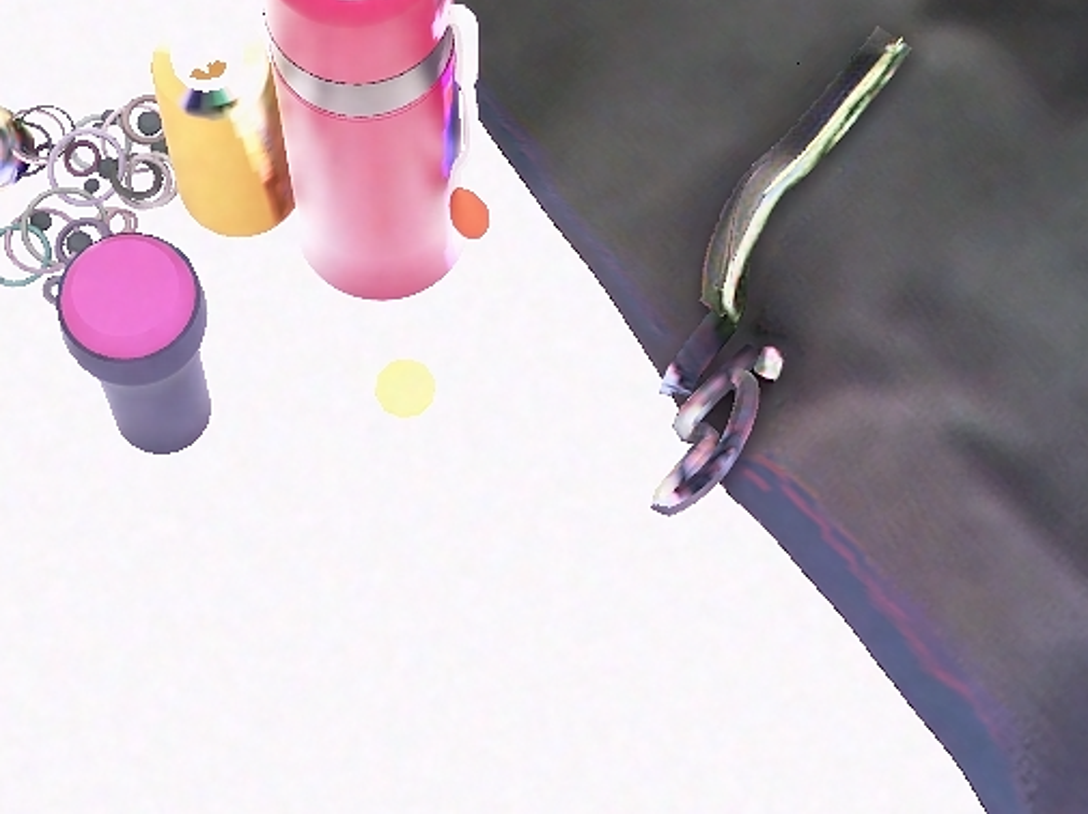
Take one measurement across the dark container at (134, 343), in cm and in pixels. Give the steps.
Actual size: about 4.9 cm
Edges: (64, 345), (202, 342)
Size in pixels = sqrt((202 - 64)^2 + (345 - 342)^2) = 138 px
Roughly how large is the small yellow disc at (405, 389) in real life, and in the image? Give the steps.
Actual size: about 2.4 cm
Edges: (405, 357), (405, 417)
Size in pixels = 417 - 357 = 60 px
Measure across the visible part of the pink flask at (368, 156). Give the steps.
Actual size: about 7.4 cm
Edges: (289, 167), (478, 141)
Size in pixels = sqrt((478 - 289)^2 + (167 - 141)^2) = 191 px
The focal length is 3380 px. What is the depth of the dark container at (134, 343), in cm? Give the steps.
Distance from the camera = focal length * actual size / size in pixels = 3380 * 4.9 / 138 = 120.0 cm
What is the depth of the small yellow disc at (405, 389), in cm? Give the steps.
Distance from the camera = focal length * actual size / size in pixels = 3380 * 2.4 / 60 = 135.2 cm
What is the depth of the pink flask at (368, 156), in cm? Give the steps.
Distance from the camera = focal length * actual size / size in pixels = 3380 * 7.4 / 191 = 131.0 cm
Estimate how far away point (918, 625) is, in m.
1.28
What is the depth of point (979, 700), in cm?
127.2
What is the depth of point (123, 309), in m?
1.21
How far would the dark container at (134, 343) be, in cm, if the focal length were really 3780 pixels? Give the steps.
Distance from the camera = focal length * actual size / size in pixels = 3780 * 4.9 / 138 = 134.2 cm
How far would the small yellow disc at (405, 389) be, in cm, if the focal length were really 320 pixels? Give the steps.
Distance from the camera = focal length * actual size / size in pixels = 320 * 2.4 / 60 = 12.8 cm
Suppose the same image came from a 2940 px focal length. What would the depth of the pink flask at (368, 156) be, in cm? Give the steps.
Distance from the camera = focal length * actual size / size in pixels = 2940 * 7.4 / 191 = 113.9 cm
